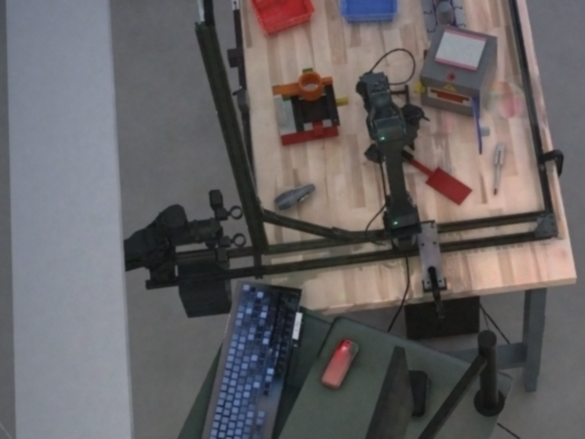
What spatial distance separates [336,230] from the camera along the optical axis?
4244mm

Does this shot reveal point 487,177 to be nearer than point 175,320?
Yes

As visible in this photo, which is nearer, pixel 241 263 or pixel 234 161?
pixel 234 161

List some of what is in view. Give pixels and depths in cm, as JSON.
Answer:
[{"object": "red basket", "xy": [279, 17], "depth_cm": 463.0}, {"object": "peel", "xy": [439, 182], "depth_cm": 435.6}, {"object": "rig", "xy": [311, 116], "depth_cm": 436.8}, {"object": "grey bottle", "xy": [302, 193], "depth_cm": 434.4}, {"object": "keyboard", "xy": [238, 405], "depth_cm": 405.3}, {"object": "oven", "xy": [458, 82], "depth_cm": 431.3}]

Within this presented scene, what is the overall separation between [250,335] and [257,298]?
0.103m

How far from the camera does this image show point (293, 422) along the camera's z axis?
3960mm

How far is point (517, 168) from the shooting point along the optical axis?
171.55 inches

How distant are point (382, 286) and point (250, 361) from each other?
1.296ft

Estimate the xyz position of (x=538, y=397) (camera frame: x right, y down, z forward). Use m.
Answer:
(0.721, 0.520, 4.959)

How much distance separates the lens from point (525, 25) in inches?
178.99

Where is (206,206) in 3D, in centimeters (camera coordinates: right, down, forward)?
(-27.2, -4.2, 534.7)

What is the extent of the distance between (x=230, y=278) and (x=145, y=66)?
1.502 metres

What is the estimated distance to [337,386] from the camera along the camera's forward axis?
397.4 centimetres

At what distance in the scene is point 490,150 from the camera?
14.395 ft

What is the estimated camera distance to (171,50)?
5.621m

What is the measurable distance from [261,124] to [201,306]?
1.686ft

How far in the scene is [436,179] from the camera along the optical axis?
171.69 inches

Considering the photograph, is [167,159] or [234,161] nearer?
[234,161]
